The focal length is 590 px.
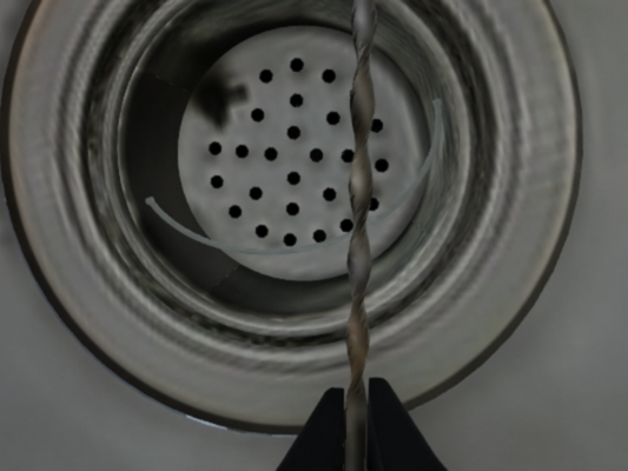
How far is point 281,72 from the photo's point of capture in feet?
0.48

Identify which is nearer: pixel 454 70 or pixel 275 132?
pixel 454 70

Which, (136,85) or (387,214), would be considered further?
(387,214)

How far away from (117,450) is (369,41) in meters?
0.09

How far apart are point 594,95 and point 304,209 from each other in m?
0.07

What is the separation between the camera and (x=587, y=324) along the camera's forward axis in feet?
0.36

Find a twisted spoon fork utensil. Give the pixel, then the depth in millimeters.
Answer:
(356,254), 100 millimeters

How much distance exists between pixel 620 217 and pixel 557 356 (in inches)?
1.11

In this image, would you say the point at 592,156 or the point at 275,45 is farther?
the point at 275,45

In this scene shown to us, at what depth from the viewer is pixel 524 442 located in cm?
11.4

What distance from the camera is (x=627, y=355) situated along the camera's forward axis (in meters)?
0.11

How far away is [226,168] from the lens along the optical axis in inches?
5.89

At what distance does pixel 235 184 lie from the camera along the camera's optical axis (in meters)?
0.15

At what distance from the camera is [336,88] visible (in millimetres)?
145

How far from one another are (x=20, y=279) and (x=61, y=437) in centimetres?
3.4

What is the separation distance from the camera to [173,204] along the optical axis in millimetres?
143

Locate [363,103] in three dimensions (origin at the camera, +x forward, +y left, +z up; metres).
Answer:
(0.097, -0.008, 0.022)

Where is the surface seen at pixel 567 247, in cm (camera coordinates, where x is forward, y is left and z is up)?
(11.0, -4.7, -0.2)
